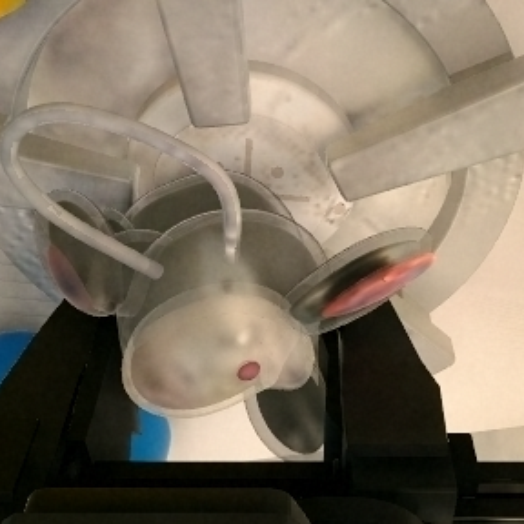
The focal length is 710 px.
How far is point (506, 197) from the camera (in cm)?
16.7
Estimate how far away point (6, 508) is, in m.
0.093
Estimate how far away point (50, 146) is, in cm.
14.6
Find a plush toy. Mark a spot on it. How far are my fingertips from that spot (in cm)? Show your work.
Where the fingertips would meet: pixel (232, 311), depth: about 13.9 cm
Plush toy: pixel (190, 301), depth: about 10.8 cm
Ahead = object depth - fingertip depth = 10.8 - 13.9 = -3.1 cm
Right of the fingertips: about -0.3 cm
Down from the fingertips: about -0.4 cm
Distance = sqrt(ahead^2 + right^2 + down^2) = sqrt((-3.1)^2 + (-0.3)^2 + (-0.4)^2) = 3.1 cm
